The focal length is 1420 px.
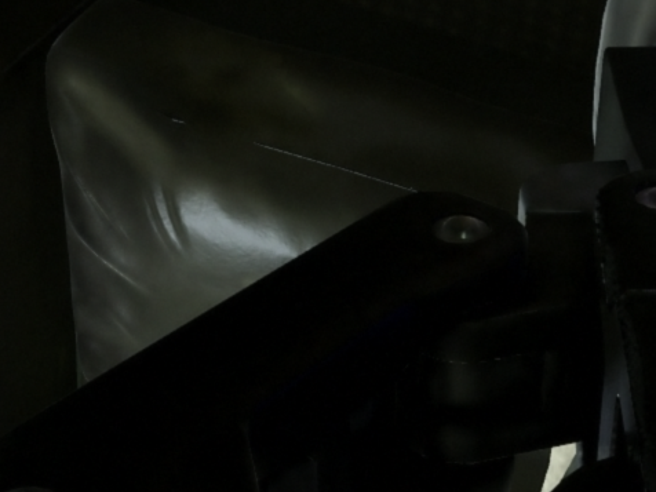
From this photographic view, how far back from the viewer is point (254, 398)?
0.326 ft

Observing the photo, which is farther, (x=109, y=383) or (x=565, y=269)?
(x=565, y=269)

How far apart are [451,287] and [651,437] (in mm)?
29

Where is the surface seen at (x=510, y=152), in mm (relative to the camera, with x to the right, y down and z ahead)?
(149, -76, 1153)

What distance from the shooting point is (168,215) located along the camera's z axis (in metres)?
1.22

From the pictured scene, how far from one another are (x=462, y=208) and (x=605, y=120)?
0.04 meters

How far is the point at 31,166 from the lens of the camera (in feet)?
4.37

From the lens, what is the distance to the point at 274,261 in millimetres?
1203

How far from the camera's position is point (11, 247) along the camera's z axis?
4.446ft

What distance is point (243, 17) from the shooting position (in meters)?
1.42

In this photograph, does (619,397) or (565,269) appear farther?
(565,269)

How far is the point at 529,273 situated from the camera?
124 millimetres

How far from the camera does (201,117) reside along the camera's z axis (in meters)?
1.18

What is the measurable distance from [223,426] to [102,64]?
114.1cm

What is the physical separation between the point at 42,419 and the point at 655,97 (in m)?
0.08

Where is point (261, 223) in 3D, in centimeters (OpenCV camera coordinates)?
(-5.6, -1.8, 118.6)

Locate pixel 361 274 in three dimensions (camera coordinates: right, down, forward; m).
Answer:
(0.003, 0.002, 0.113)

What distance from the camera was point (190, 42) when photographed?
121.6cm

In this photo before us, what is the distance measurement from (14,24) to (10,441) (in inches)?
48.21

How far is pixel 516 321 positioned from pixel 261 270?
3.608 feet
